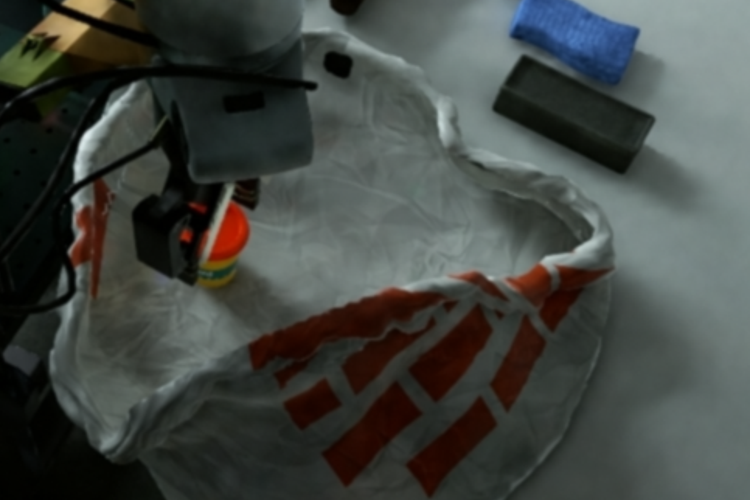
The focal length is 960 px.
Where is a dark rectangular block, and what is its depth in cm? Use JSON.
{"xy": [583, 115], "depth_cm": 79.7}
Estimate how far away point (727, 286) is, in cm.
75.0
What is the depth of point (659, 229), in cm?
77.6
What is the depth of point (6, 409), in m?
0.755
